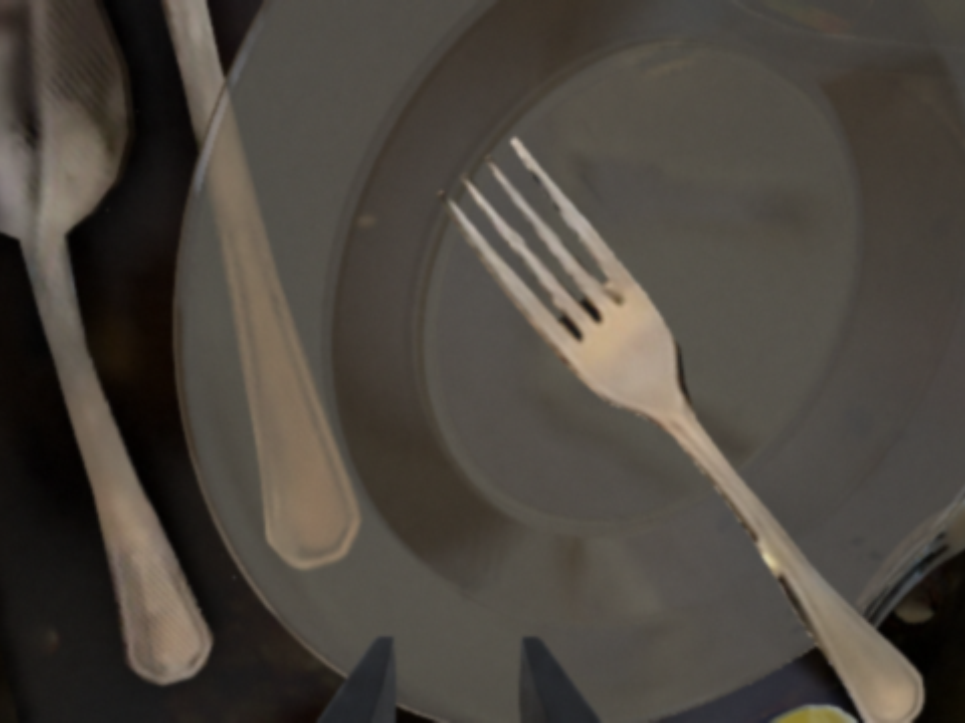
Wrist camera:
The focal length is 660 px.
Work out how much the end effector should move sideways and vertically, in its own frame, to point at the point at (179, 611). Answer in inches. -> It's 2.5 in to the left and 0.6 in down.
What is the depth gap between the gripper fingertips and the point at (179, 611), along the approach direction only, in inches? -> Around 1.2 in to go.
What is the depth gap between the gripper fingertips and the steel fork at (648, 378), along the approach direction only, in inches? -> Around 2.1 in to go.
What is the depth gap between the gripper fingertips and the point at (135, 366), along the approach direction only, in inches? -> Around 1.3 in to go.
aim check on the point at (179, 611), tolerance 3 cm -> no
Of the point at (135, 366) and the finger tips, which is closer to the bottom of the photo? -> The finger tips are closer to the bottom edge than the point at (135, 366).
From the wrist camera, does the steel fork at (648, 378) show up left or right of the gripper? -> I'd say right.
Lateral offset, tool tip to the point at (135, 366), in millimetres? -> Approximately 64 mm to the left.
